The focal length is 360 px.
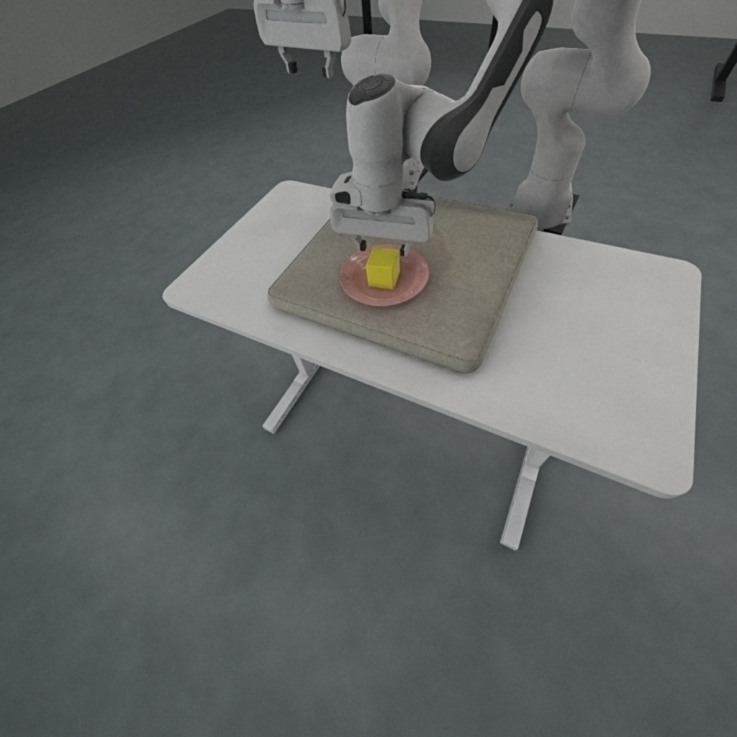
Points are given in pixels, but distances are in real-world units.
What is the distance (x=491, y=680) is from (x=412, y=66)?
5.430 ft

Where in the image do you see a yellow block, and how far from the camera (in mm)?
(383, 278), 787 mm

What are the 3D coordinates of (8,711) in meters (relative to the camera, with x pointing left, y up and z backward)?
(1.065, -1.014, -1.072)

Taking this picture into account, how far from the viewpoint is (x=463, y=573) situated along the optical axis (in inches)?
45.78

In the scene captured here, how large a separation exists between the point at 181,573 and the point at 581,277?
1513mm

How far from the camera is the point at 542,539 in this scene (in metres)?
1.20

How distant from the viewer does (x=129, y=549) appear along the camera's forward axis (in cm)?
129.5

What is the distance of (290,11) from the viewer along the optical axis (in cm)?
67.9

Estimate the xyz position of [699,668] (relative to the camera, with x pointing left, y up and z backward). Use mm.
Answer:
(-906, -819, -990)

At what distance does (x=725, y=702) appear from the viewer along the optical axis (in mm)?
949

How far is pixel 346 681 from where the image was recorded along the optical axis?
1.04m

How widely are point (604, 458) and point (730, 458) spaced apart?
43.78 inches

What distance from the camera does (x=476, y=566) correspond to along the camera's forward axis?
3.838 ft

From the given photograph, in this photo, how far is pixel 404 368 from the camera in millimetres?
757

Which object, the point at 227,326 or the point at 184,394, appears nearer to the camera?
the point at 227,326

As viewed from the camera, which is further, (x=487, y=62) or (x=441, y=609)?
(x=441, y=609)

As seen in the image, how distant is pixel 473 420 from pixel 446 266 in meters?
0.37

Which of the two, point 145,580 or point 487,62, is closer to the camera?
point 487,62
